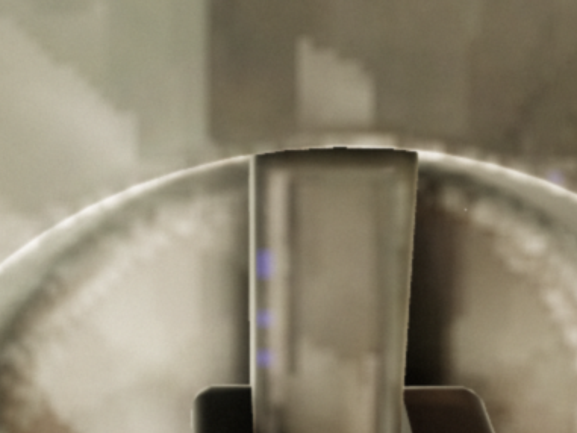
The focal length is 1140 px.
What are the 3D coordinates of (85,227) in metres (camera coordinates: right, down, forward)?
(-0.015, 0.001, 0.083)

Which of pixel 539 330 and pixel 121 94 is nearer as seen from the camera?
pixel 121 94

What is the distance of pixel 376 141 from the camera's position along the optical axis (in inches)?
2.71

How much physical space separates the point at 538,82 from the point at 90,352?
0.044 m

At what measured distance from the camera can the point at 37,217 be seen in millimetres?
70

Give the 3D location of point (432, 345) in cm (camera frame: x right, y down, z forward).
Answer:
(1.2, 1.1, 9.5)

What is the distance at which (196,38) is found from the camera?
0.065 metres

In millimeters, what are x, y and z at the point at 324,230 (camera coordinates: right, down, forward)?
(2, 1, 72)

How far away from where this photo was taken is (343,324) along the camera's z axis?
0.075 metres

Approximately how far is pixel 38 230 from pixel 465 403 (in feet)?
0.118

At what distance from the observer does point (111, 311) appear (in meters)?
0.091

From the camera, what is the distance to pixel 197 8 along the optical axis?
64 millimetres

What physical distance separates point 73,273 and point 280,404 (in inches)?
0.81

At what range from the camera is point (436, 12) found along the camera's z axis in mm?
65

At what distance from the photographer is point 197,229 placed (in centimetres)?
8.8

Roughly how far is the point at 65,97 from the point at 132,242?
0.023 m

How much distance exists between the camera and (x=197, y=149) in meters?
0.068
